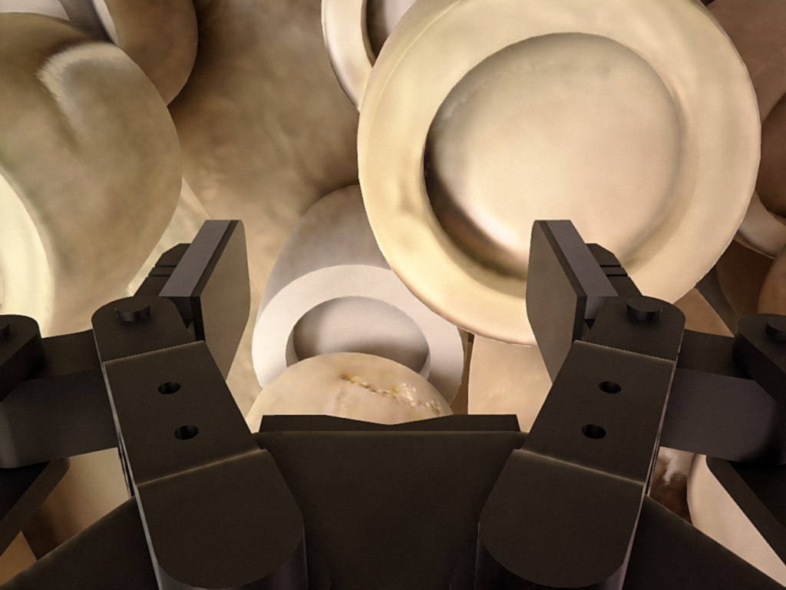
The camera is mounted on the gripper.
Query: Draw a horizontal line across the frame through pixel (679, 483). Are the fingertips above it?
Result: Yes.
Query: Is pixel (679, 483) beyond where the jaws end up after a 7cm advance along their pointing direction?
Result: Yes.
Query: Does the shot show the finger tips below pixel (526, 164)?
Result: Yes.
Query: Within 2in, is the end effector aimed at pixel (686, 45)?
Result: No.
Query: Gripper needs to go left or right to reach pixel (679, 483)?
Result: Right.
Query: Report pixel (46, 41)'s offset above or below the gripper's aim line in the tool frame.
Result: 1.9cm up.
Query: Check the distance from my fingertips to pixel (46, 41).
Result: 23.0cm.
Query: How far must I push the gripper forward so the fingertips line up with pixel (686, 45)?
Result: 8.8cm.
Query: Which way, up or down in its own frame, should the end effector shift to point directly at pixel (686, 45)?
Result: Up.
